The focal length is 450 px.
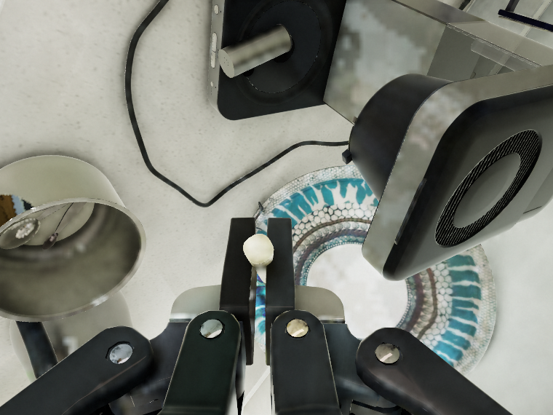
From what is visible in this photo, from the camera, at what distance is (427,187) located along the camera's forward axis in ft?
1.03

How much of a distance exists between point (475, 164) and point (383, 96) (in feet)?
0.35

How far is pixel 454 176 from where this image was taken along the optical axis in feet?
1.03

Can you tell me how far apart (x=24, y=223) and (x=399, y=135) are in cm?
43.7

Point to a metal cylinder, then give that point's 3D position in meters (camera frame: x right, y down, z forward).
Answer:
[271,43], at (-0.005, -0.183, 0.498)

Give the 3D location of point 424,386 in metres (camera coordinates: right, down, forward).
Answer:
(0.028, 0.033, 0.083)

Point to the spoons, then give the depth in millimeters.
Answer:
[23,231], 526 millimeters

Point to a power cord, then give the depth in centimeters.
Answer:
[136, 132], 51.1 centimeters

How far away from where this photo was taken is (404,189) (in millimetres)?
330

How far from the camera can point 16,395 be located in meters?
0.08

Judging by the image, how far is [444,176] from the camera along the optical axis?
0.31m

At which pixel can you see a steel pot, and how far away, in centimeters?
[52, 275], 55.7 centimeters

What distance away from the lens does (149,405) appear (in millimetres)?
94

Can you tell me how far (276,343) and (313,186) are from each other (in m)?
0.65

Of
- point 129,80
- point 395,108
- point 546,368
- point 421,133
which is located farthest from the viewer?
point 546,368

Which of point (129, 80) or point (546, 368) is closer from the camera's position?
point (129, 80)

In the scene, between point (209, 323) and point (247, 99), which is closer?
point (209, 323)

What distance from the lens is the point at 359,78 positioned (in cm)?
57.1

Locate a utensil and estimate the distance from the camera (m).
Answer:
[260,253], 0.096 m

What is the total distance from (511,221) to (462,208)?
12.5 centimetres

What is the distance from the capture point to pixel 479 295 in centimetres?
68.3

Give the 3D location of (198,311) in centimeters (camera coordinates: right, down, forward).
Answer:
(-1.8, 2.5, 10.5)
